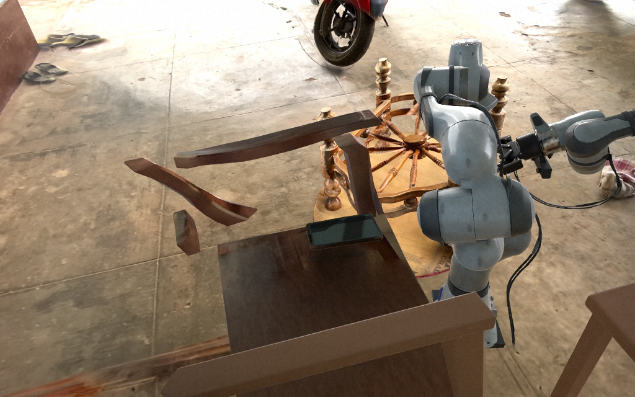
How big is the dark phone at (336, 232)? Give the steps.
Actual size: about 17.0 cm
Edges: (308, 237), (378, 225)
Size in the image = sqrt((378 - 308)^2 + (237 - 225)^2) = 71 px
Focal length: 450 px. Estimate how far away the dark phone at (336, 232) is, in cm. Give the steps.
Distance from the camera = focal length * actual size / size in the image = 450 * 17.0 / 71 = 107.7 cm
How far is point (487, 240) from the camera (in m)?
0.915
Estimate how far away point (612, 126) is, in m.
1.148
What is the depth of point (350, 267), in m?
1.034
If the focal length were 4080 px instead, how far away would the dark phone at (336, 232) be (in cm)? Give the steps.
Distance from the camera = focal length * actual size / size in the image = 4080 * 17.0 / 71 = 976.9 cm
